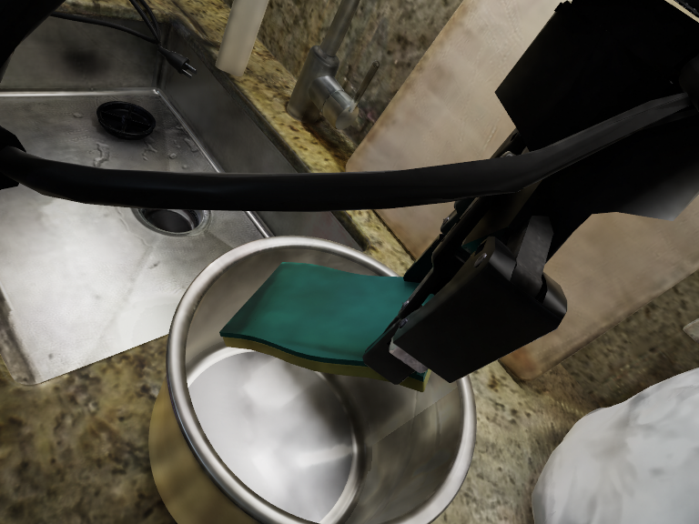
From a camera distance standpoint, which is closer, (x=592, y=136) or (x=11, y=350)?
(x=592, y=136)

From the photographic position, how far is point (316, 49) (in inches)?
25.14

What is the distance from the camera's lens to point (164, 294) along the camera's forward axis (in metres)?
0.583

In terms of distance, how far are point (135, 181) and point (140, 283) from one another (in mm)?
567

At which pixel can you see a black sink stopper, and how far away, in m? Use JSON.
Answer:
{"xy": [115, 116], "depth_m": 0.718}

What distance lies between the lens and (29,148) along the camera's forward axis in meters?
0.628

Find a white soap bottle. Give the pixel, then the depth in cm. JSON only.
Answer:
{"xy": [240, 30], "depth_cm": 64.5}

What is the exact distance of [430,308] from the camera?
147 millimetres

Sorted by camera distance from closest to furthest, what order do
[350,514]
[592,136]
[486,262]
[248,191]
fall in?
1. [248,191]
2. [592,136]
3. [486,262]
4. [350,514]

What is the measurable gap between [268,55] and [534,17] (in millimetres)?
466

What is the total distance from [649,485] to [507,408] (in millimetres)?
177

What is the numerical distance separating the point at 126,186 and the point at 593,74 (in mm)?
124

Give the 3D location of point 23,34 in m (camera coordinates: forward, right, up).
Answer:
(0.055, -0.039, 0.028)

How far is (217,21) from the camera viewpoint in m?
0.778

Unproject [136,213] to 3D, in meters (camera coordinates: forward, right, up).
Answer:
(0.646, -0.304, 0.069)

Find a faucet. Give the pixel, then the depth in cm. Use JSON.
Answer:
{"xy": [312, 96], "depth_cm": 65.5}

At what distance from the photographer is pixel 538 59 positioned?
14.3 centimetres

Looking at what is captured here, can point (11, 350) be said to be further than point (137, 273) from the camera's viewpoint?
No

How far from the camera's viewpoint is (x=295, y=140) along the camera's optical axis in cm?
65.5

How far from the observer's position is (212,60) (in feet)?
2.271

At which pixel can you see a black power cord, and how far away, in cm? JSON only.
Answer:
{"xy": [181, 63], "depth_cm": 65.4}
